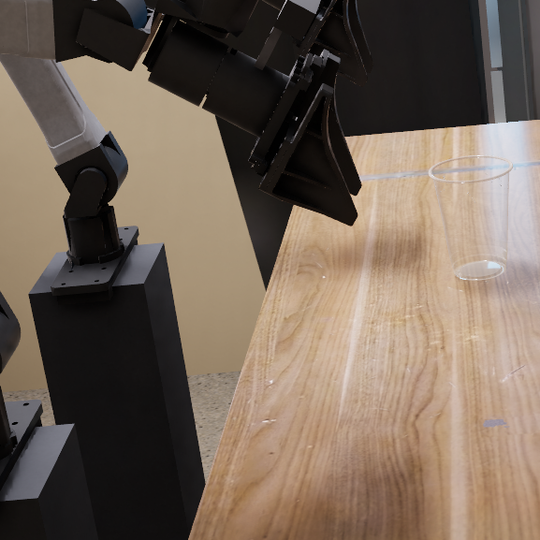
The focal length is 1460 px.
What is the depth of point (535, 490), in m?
1.20
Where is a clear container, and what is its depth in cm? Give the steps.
Position in the image: (475, 176)
Opposite edges: (465, 279), (471, 155)
Size in pixels = sqrt((471 - 465)^2 + (279 - 155)^2) = 124 px
Physical size ≈ 14.4 cm
Depth = focal length * physical size / size in pixels = 1460 * 14.4 / 124 = 169.5 cm
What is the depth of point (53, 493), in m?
1.32
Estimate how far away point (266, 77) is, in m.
1.21
